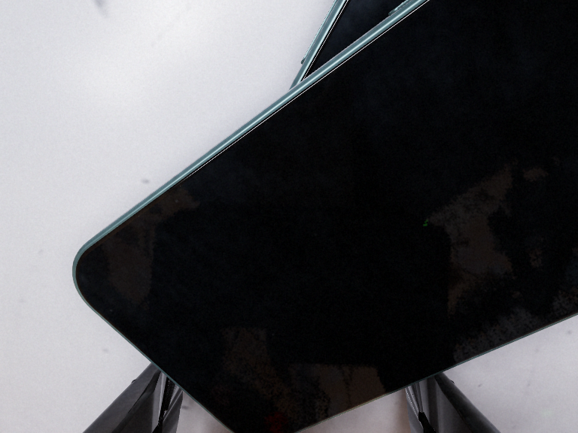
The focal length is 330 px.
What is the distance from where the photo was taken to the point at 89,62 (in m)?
0.075

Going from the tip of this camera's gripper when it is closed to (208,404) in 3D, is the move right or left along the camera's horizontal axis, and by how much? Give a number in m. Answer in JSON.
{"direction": "left", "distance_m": 0.022}

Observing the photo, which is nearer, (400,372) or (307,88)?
(307,88)

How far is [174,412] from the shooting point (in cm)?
9.5

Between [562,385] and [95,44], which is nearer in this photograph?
[95,44]

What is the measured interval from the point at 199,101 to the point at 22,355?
10.2 centimetres

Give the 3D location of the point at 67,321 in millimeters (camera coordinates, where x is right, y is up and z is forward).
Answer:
(-68, -32, 102)

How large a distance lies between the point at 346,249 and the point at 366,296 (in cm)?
1.2

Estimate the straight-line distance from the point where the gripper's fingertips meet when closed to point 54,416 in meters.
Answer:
0.090

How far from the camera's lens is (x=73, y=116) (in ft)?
0.262

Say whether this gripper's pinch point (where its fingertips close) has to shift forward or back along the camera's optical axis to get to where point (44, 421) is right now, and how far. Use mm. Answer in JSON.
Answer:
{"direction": "forward", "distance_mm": 21}

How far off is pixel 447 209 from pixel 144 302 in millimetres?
64

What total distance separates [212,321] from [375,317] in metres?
0.036

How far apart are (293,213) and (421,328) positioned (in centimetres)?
3.9

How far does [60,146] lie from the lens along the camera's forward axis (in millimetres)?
83

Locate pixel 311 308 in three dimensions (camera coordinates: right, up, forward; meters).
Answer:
(0.005, -0.020, 0.071)

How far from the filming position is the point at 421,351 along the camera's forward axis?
75mm

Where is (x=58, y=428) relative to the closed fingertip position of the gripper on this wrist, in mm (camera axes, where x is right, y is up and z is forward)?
(-84, -32, 22)

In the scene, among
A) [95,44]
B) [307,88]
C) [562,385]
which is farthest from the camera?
[562,385]

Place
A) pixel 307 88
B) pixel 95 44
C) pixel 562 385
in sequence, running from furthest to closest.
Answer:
pixel 562 385 > pixel 95 44 > pixel 307 88

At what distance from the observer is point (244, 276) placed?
68 millimetres

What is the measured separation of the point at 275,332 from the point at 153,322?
27 mm

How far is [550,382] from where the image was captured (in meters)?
0.100

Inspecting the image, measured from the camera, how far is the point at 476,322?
7.1 cm

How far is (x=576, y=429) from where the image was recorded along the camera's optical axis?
105mm

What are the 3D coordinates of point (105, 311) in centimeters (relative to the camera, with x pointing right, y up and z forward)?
(-4.0, -2.1, 7.3)

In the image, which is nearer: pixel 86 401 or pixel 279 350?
pixel 279 350
